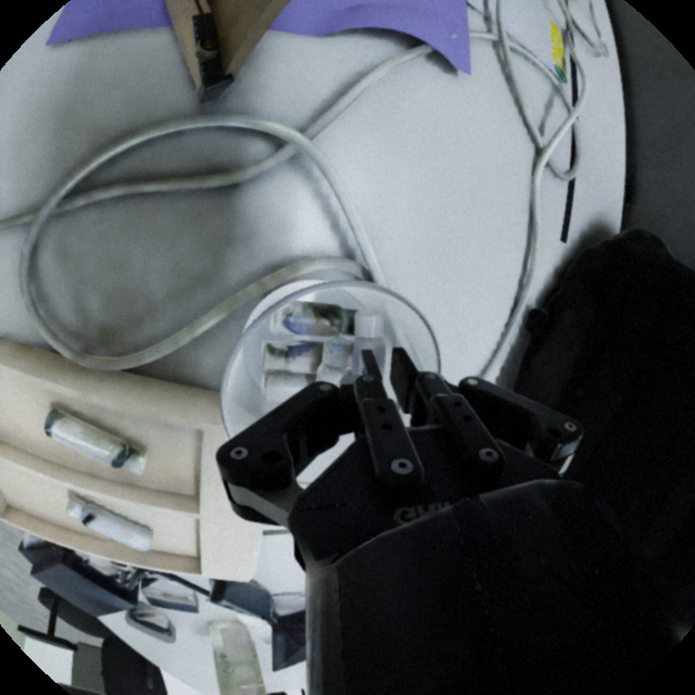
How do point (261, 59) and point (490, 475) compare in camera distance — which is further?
point (261, 59)

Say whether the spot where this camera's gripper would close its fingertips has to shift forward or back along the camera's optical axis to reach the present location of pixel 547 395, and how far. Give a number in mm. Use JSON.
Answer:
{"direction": "forward", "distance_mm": 61}

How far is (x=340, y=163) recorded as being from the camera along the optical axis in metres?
0.17

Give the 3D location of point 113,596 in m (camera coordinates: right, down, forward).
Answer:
(-0.259, 0.275, 0.185)

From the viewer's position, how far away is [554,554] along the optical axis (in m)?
0.03

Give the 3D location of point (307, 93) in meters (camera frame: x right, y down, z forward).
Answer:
(-0.025, -0.163, 0.149)

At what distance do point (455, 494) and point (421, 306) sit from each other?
17.7 cm

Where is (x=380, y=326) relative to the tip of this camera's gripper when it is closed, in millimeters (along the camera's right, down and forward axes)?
(0, -22, 5)

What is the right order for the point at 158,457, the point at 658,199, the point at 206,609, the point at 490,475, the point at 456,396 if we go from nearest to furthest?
the point at 490,475
the point at 456,396
the point at 158,457
the point at 658,199
the point at 206,609

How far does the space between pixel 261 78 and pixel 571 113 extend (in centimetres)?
27.3

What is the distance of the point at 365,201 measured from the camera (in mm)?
188

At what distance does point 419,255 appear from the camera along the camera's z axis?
8.46 inches

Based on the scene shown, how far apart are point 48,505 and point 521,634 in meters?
0.35

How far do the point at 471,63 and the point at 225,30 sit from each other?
0.20m

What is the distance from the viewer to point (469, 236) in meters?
0.22

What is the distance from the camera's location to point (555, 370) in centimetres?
23.4

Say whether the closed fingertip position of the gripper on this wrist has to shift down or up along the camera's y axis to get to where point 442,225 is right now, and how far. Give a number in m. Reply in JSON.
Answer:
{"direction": "up", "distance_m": 0.102}

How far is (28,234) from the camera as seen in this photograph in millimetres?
102

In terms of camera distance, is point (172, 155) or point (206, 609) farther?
point (206, 609)

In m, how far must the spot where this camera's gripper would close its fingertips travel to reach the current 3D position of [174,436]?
0.15

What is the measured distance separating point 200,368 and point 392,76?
0.25 m

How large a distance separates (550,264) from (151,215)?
1.151ft

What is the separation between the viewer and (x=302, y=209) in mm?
178

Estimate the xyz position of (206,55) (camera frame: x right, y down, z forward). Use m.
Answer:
(-0.073, -0.151, 0.095)

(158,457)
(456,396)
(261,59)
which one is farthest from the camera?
(158,457)

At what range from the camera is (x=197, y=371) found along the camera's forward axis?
19.2 centimetres

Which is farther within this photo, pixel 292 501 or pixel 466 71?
pixel 466 71
